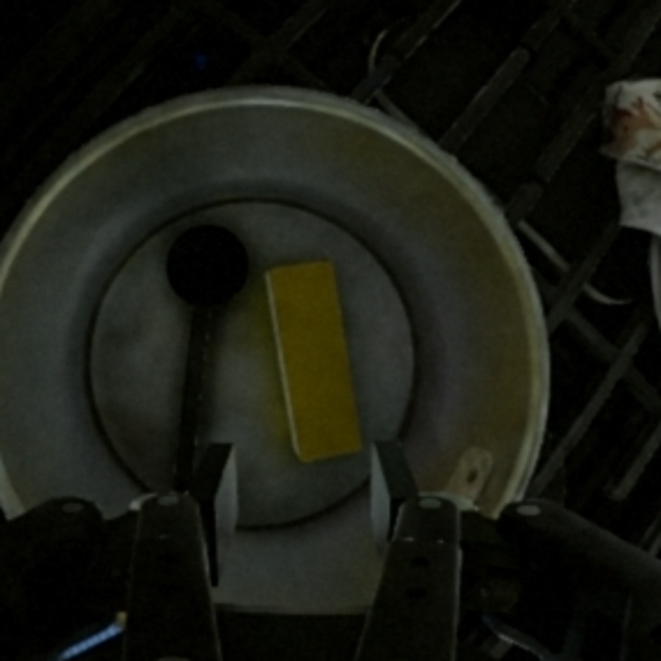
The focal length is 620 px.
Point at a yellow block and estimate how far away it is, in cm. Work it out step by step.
Location: (298, 302)
Endpoints: (297, 264), (329, 456)
Size in the image = sqrt((329 - 297)^2 + (456 - 264)^2) = 195 px
True size: about 8.2 cm
Distance = focal length * true size / size in the image = 620 * 8.2 / 195 = 26.1 cm
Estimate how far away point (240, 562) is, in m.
0.248
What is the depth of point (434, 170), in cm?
20.4
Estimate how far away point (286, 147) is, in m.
0.228
